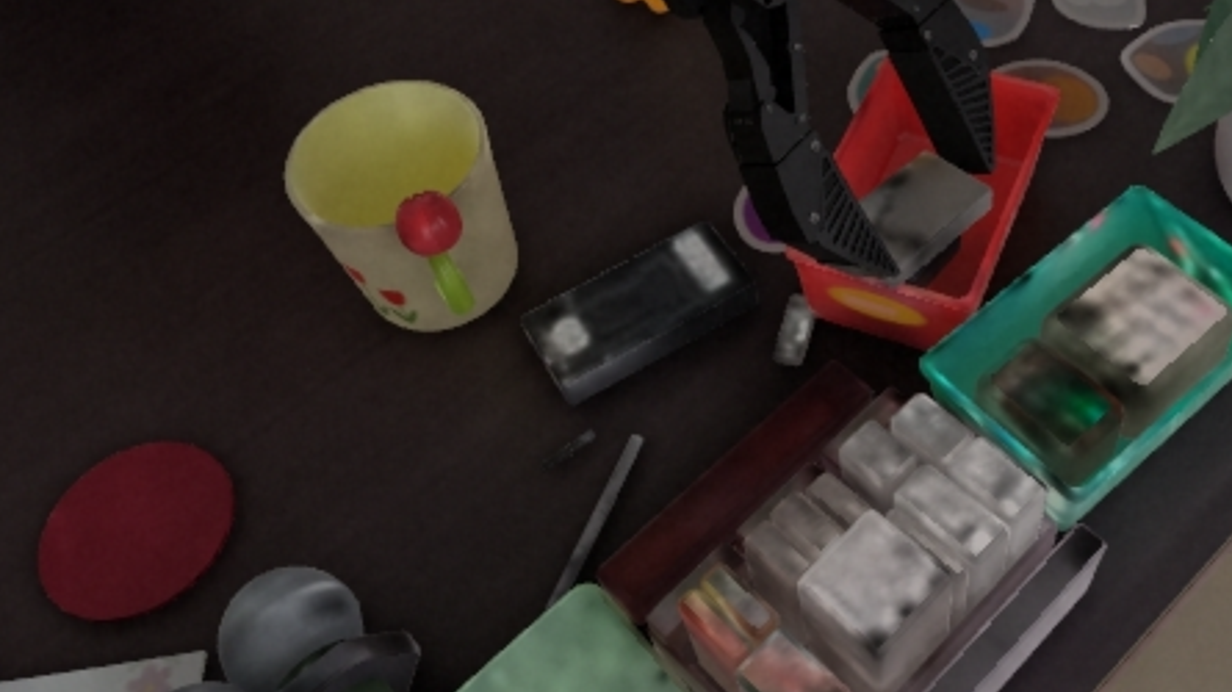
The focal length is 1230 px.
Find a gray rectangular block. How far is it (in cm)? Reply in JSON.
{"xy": [945, 200], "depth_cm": 53.4}
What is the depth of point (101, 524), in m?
0.57
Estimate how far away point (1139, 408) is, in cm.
53.1
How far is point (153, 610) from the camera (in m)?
0.55
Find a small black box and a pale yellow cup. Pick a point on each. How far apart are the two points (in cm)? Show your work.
Small black box: at (668, 292), depth ≈ 60.9 cm
Pale yellow cup: at (449, 239), depth ≈ 53.4 cm
Difference in the image plane ≈ 9.1 cm
Depth difference = 60.9 − 53.4 = 7.5 cm
Distance = √(difference in the image plane² + depth difference²) = √(9.1² + 7.5²) = 11.8 cm
